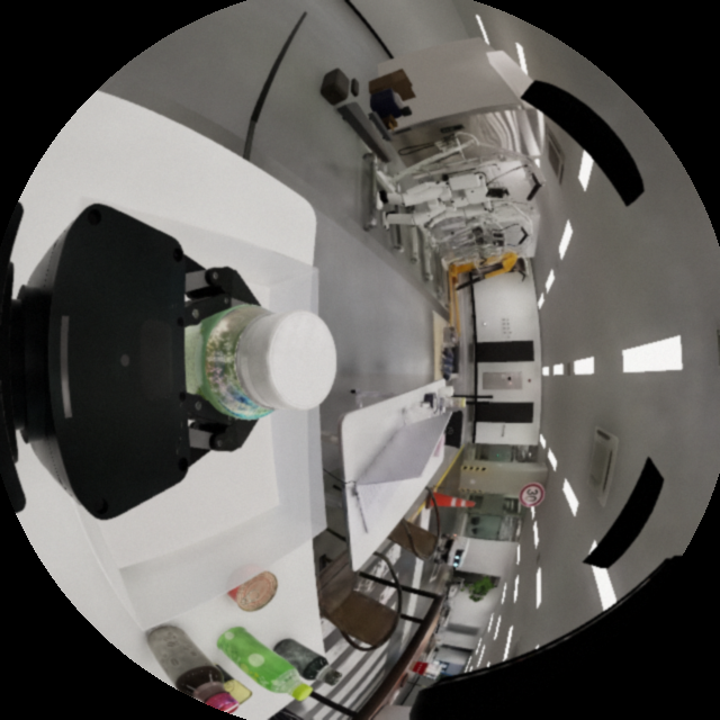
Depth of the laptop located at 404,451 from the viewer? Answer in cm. Looks like 75.5 centimetres.
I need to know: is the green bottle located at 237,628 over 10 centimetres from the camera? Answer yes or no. yes
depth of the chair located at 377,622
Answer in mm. Close to 955 millimetres.
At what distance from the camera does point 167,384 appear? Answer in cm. Roughly 6.3 centimetres.
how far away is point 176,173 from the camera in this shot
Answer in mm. It's about 197 millimetres away.
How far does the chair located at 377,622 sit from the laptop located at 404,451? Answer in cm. Around 126.1 centimetres.
